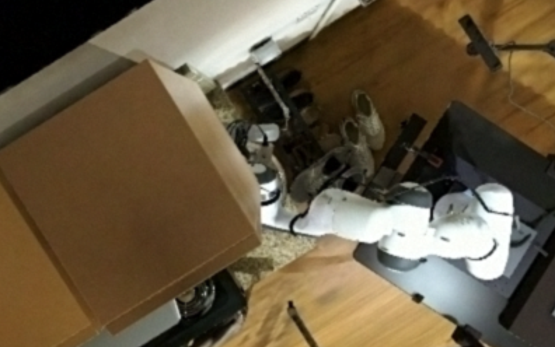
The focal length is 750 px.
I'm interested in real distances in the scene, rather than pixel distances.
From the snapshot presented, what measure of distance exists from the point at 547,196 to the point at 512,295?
0.339 m

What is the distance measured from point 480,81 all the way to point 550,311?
1228 mm

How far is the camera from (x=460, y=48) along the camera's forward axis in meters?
3.240

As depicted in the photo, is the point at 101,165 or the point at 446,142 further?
the point at 446,142

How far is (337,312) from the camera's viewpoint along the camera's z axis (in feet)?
10.896

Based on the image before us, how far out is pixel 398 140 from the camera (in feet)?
10.499

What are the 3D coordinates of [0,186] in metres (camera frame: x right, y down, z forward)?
(-0.372, 0.017, 1.003)

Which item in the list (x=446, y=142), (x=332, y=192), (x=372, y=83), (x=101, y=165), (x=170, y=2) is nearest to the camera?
(x=170, y=2)

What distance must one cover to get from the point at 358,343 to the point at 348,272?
12.61 inches

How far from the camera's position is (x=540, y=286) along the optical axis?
2341 millimetres

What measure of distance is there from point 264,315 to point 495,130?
1.414m

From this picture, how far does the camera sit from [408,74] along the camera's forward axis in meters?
3.244

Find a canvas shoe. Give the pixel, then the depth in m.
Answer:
(363,102), 3.221 m

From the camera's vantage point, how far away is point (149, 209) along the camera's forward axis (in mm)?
1010

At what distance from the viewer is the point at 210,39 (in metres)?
1.376

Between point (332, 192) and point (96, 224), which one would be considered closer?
point (96, 224)

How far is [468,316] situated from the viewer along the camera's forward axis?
2.433m

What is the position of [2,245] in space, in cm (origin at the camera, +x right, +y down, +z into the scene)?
(-37.1, 9.7, 100.9)
